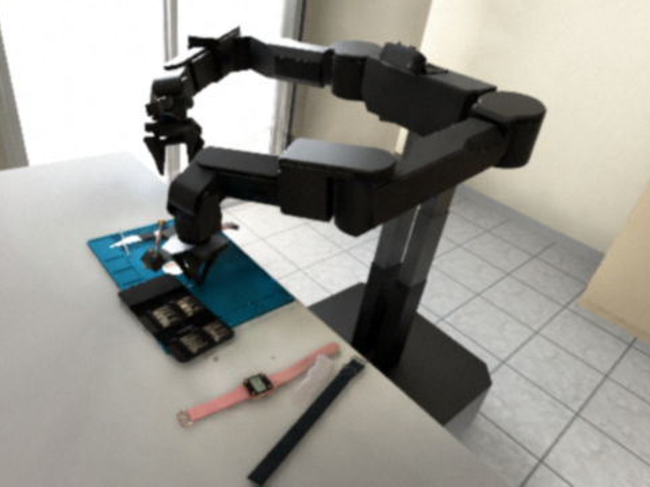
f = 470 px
- The pink watch strap located at <294, 368> — depth (cm)? Leave out the unit.
= 73.1
- Where along the depth axis is the blue silicone work mat located at <236, 300>, counting from the camera (cm)? Leave out the unit.
= 84.3
- What depth does the camera see the black bit case located at <153, 303> at (cm)? Leave out the unit.
= 80.1
- Estimate how far from the lens the point at <255, 161> is. Give it in cm. Leave out the unit.
= 73.1
- Distance, the pink watch strap located at <294, 368> to the pink digital watch located at <263, 384> (cm)? Leave out the unit.
= 6.1
